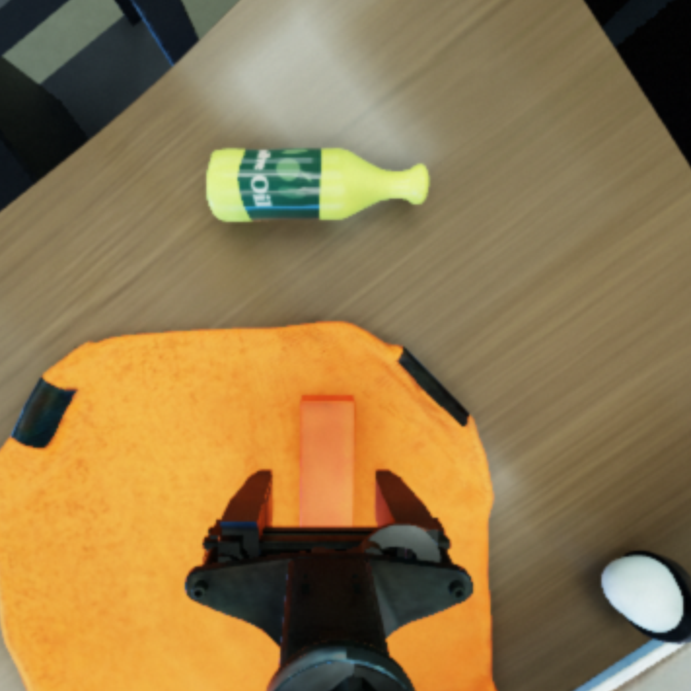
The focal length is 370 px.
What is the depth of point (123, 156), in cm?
20.0
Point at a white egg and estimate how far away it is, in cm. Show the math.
Location: (666, 590)
Edge pixels: (629, 622), (686, 570)
Size in the image = sqrt((686 - 629)^2 + (622 - 570)^2) = 77 px
Physical size: about 4.0 cm
Depth = focal length * physical size / size in the image = 370 * 4.0 / 77 = 19.2 cm
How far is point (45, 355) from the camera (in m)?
0.21
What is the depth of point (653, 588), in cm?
18.7
